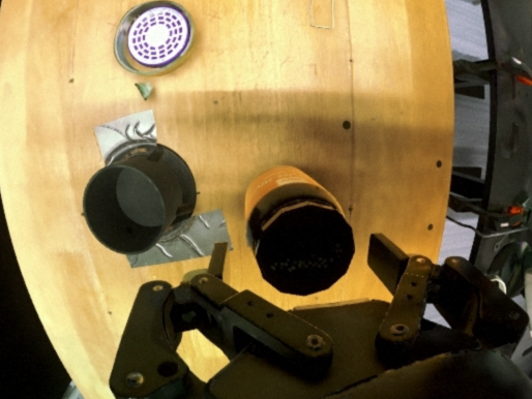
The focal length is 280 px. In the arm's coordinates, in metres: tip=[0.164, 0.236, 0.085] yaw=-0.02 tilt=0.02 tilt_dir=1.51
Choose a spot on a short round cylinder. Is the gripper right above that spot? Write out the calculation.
Short round cylinder: pixel (194, 42)
Where the gripper would land: (276, 198)
Gap right in the picture ≈ -0.074 m
Gap up in the picture ≈ 0.157 m
Picture right, in the arm's axes = (cos(yaw), sin(yaw)) = (cos(-0.02), sin(-0.02)) = (1.000, -0.020)
Picture up, in the arm's axes = (-sin(yaw), cos(yaw)) = (0.020, 1.000)
Move = gap right × picture right + gap up × picture up = -0.074 × (1.000, -0.020) + 0.157 × (0.020, 1.000) = (-0.071, 0.158) m
New position = tip + move = (0.164, 0.236) + (-0.071, 0.158) = (0.093, 0.394) m
Distance to move = √((-0.071)² + 0.158²) = 0.173 m
Lined up (within 0.02 m)? 0.173 ≥ 0.02, so no
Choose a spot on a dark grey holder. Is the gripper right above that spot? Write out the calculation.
Dark grey holder: pixel (139, 218)
Where the gripper would land: (276, 198)
Gap right in the picture ≈ -0.147 m
Gap up in the picture ≈ -0.016 m
Picture right, in the arm's axes = (cos(yaw), sin(yaw)) = (cos(-0.02), sin(-0.02)) = (1.000, -0.020)
Picture up, in the arm's axes = (-sin(yaw), cos(yaw)) = (0.020, 1.000)
Move = gap right × picture right + gap up × picture up = -0.147 × (1.000, -0.020) + (-0.016) × (0.020, 1.000) = (-0.147, -0.013) m
New position = tip + move = (0.164, 0.236) + (-0.147, -0.013) = (0.017, 0.223) m
Distance to move = √((-0.147)² + (-0.013)²) = 0.148 m
Lined up (within 0.02 m)? 0.148 ≥ 0.02, so no
